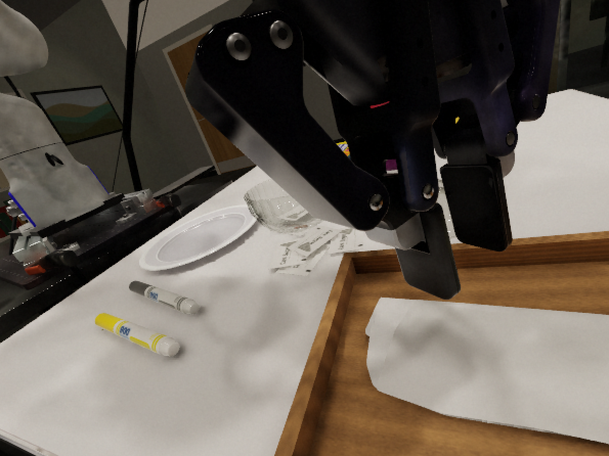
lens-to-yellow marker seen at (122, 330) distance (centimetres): 26.9
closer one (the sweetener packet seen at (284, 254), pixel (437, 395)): pixel (437, 395)
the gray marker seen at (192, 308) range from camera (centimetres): 27.2
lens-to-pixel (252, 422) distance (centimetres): 16.6
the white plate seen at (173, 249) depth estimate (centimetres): 44.7
